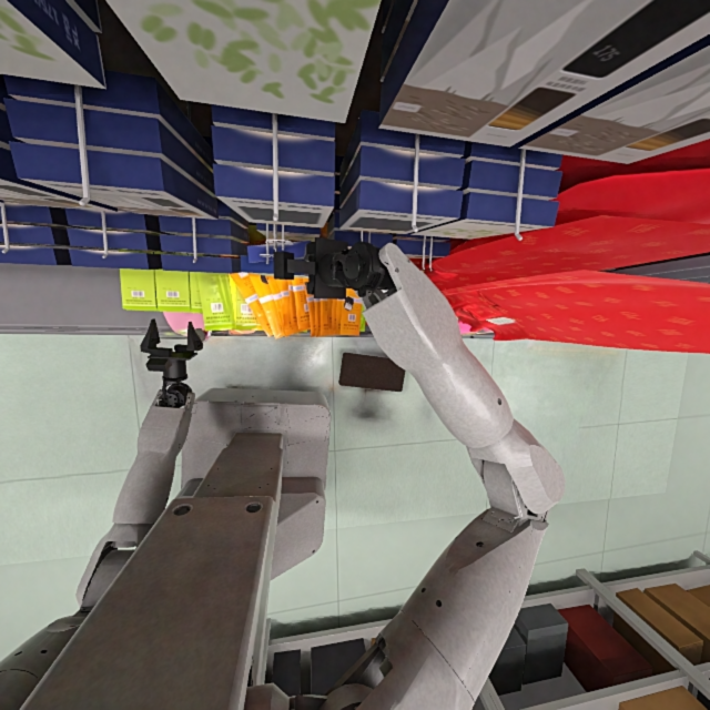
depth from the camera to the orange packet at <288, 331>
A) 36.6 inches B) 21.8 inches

A)

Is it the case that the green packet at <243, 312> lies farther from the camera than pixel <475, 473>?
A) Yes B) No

B)

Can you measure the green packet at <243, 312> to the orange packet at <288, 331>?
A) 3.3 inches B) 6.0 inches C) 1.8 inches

B)

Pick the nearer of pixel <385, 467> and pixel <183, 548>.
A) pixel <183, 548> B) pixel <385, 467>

A)

